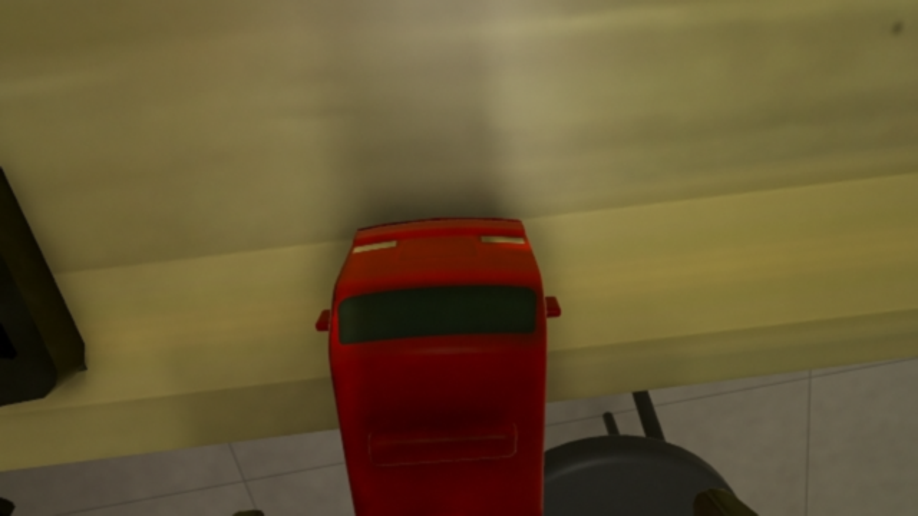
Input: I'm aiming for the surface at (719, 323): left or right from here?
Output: Right.
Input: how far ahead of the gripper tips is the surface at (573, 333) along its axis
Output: 0.048 metres.
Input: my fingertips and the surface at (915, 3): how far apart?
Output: 0.146 metres.
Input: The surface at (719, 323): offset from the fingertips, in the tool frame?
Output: 0.067 metres to the right; 0.013 metres up; 0.050 metres forward.
